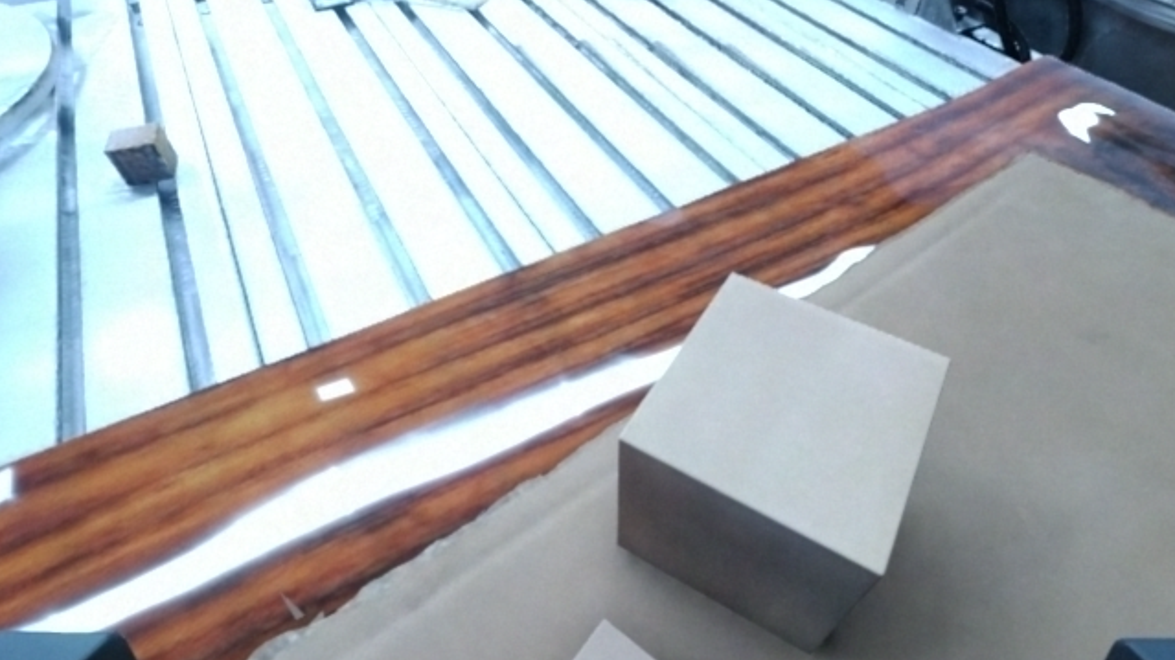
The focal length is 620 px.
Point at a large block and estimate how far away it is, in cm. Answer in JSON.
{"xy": [754, 478], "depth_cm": 12.9}
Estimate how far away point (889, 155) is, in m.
0.326
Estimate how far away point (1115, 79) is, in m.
0.389
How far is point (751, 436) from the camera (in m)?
0.135
